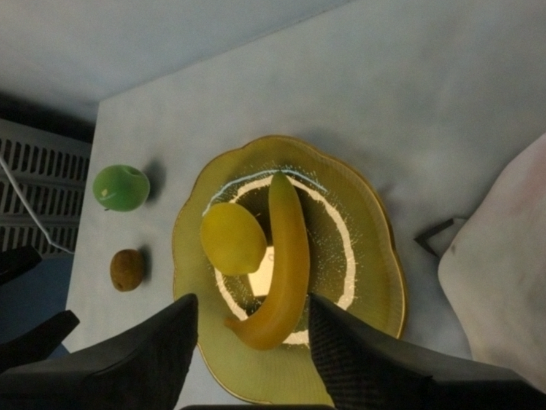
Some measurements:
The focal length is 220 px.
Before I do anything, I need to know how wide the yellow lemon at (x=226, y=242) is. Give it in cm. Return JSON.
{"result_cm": 6.5}
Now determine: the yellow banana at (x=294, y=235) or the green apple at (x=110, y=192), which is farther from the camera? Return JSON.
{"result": "green apple"}
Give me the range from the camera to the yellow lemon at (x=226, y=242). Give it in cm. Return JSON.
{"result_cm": 20.8}
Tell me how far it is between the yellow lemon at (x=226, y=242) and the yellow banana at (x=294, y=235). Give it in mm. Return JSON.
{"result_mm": 63}
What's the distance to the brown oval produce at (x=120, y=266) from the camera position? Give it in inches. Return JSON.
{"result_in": 13.4}
